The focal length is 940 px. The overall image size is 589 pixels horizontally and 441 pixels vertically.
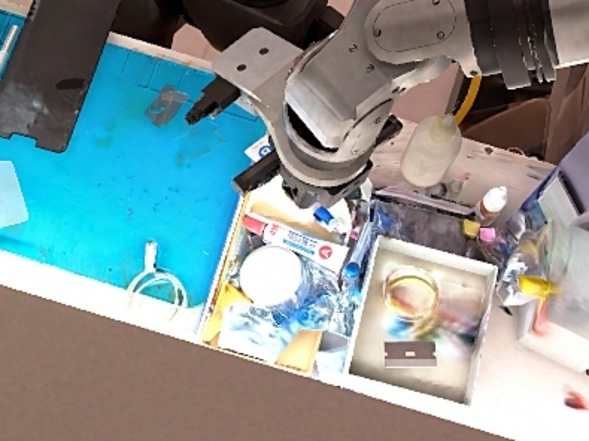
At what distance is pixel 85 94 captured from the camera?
78.2 centimetres

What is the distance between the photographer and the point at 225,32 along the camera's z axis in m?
0.94

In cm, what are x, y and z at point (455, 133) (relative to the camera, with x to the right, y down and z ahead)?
(12.1, -6.5, 72.0)

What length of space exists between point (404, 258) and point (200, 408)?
0.34 metres

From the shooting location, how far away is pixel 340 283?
2.445 feet

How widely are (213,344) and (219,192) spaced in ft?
0.42

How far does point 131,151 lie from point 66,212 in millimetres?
73

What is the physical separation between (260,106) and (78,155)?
22.6 centimetres

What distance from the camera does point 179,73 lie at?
799mm

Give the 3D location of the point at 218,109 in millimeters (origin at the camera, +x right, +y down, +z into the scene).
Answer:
(-49, -71, 608)

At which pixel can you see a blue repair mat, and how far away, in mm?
(155, 191), 760 mm

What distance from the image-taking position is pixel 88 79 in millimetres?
786

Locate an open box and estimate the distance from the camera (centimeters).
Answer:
[462,318], 71.2 centimeters

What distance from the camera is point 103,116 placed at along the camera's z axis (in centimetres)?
77.8

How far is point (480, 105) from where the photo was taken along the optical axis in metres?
1.57

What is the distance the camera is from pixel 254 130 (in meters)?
0.79
